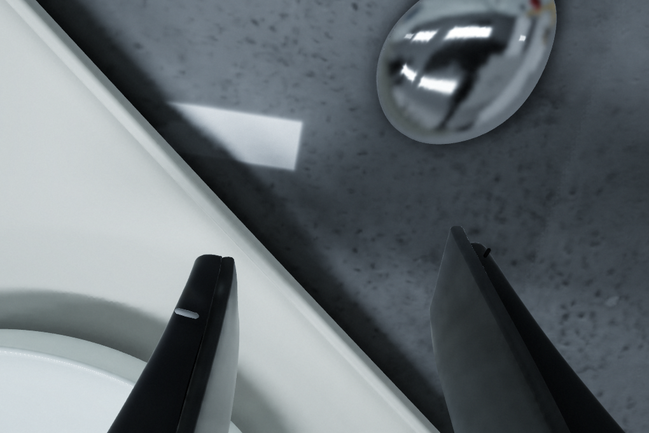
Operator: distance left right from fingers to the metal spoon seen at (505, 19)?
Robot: right: 4.0 centimetres
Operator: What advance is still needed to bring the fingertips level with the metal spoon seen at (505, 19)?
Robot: ~5.4 centimetres
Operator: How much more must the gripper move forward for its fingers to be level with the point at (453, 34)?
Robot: ~5.5 centimetres
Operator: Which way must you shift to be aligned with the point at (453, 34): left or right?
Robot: right
